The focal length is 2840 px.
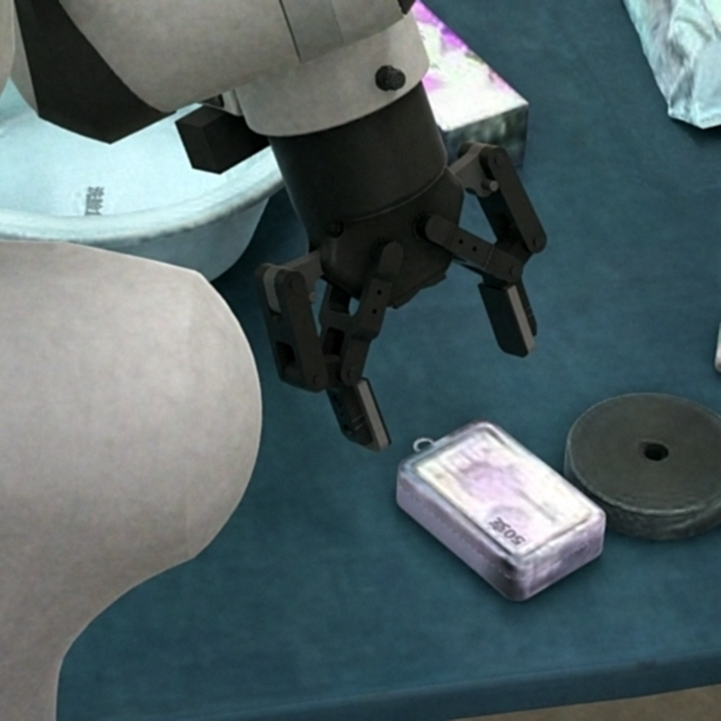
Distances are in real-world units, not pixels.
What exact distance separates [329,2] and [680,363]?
40.7 cm

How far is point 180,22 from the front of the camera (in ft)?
3.702

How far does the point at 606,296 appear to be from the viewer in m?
1.514

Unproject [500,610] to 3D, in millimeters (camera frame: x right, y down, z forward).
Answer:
(66, 118, 1338)

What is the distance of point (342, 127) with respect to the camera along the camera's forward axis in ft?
4.132

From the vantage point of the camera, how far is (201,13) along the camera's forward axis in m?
1.129

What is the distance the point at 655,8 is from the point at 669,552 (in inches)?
16.93

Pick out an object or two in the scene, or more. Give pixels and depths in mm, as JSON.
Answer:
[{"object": "pale purple small box", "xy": [507, 491], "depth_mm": 1362}]

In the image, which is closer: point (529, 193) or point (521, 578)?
point (521, 578)

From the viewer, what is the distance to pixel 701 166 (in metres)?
1.603

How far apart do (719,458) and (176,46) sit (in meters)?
0.400

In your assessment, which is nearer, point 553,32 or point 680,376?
point 680,376

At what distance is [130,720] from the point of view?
128.1cm

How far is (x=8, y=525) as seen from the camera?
2.854 ft

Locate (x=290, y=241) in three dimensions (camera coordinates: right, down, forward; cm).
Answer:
(-3.8, -6.4, 154.2)

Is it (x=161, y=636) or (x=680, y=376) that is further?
(x=680, y=376)

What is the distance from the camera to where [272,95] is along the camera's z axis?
1253 millimetres

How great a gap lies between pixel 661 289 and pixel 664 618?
24.3 cm
